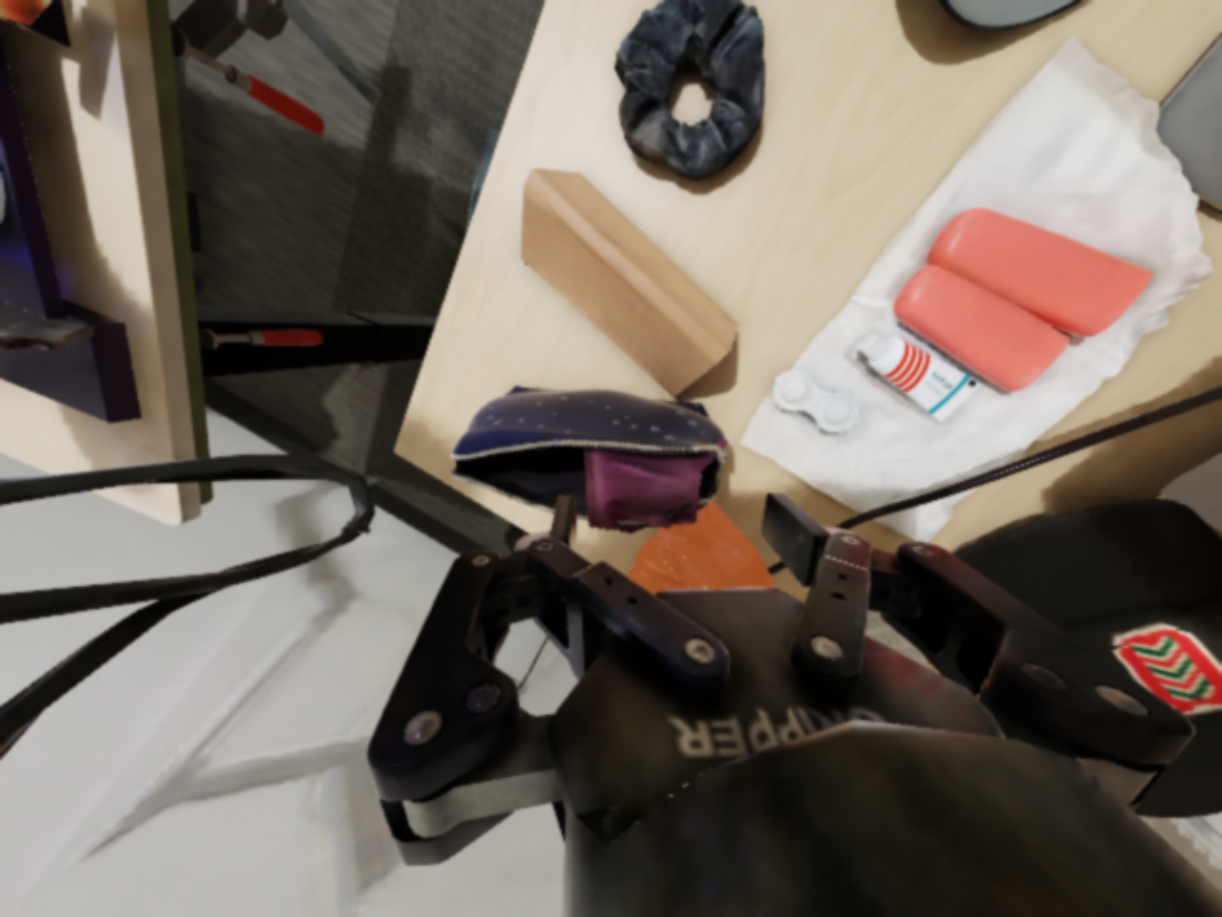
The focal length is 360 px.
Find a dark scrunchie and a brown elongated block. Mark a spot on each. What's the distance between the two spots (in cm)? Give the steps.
Dark scrunchie: pixel (739, 88), depth ≈ 21.3 cm
Brown elongated block: pixel (640, 293), depth ≈ 22.3 cm
Offset in the image plane ≈ 13.2 cm
Depth offset = 22.3 − 21.3 = 1.0 cm
Total distance = √(offset in the image plane² + depth offset²) = √(13.2² + 1.0²) = 13.2 cm
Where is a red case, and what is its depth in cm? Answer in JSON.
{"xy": [1087, 302], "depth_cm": 21.7}
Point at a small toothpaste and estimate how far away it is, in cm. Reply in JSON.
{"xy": [934, 396], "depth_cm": 25.9}
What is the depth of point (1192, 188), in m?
0.206
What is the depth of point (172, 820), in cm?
56.1
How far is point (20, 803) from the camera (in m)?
0.511
